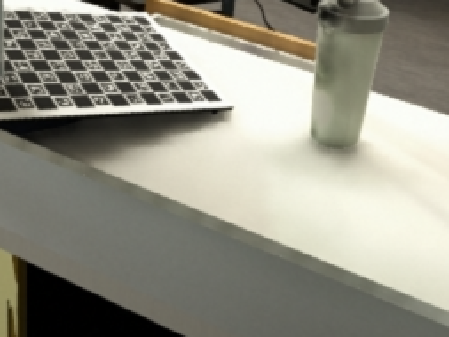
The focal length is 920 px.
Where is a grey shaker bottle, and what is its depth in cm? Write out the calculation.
Position in the image: (334, 110)
Edges: (316, 51), (377, 55)
Size in the image = √((377 − 316)² + (55 − 51)²) = 61 px
Real size ≈ 7.8 cm
Distance from the camera = focal length × real size ÷ size in the image = 920 × 7.8 ÷ 61 = 117.6 cm
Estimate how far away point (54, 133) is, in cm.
116.8
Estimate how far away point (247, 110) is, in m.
1.298
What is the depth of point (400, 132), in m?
1.290
